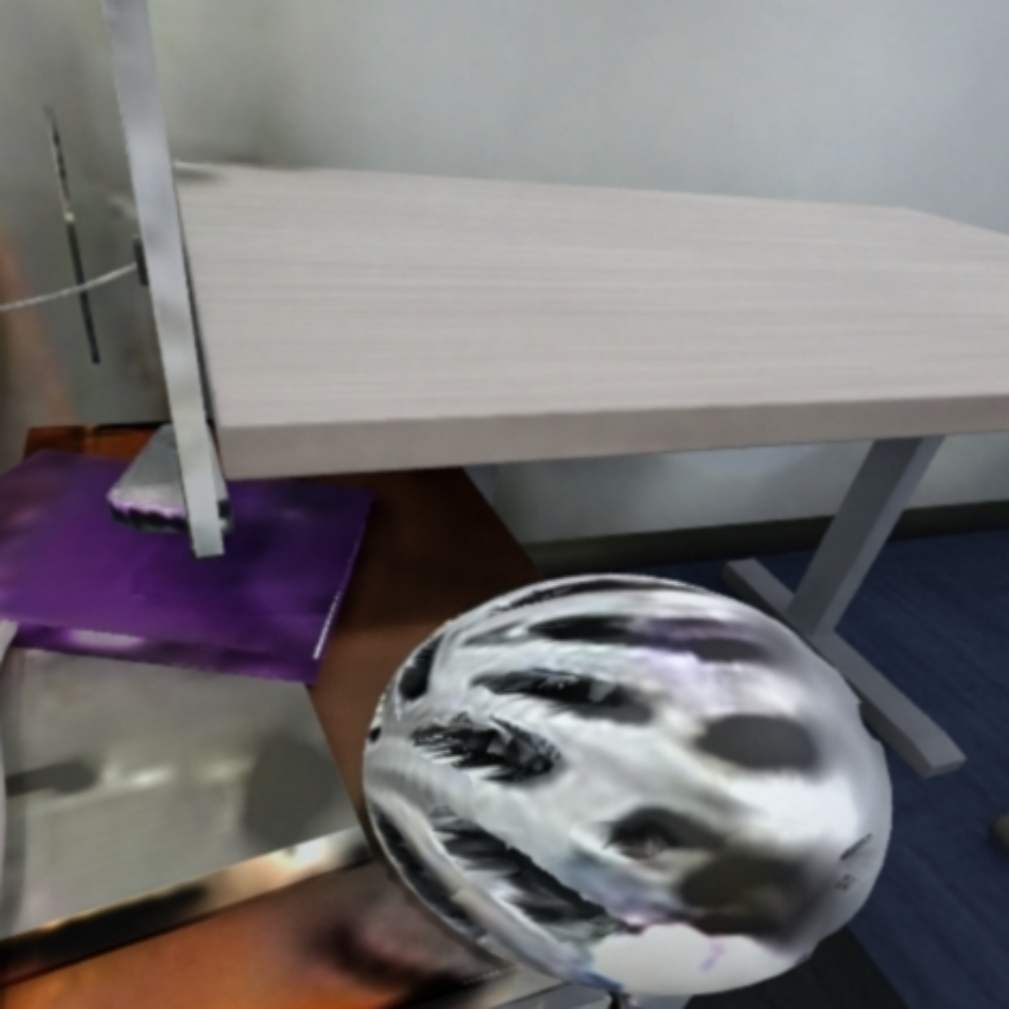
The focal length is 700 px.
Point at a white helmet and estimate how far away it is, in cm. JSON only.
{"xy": [678, 841], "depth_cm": 26.7}
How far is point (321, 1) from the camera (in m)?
0.828
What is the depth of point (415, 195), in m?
0.804
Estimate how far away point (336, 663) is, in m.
0.444
